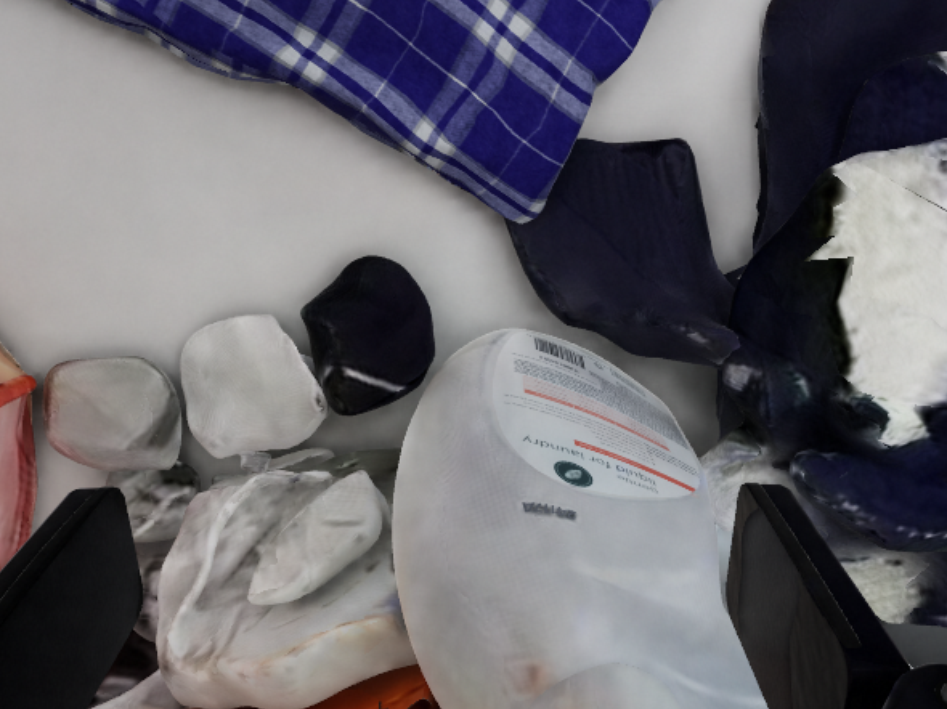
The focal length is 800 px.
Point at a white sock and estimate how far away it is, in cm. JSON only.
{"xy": [235, 387], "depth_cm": 44.9}
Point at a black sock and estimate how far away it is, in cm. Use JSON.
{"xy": [366, 368], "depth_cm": 42.6}
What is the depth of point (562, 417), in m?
0.364
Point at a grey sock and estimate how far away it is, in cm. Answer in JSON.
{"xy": [129, 405], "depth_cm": 45.9}
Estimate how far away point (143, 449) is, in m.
0.460
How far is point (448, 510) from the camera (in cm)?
30.7
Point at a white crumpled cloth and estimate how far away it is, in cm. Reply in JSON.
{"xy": [254, 631], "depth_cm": 37.2}
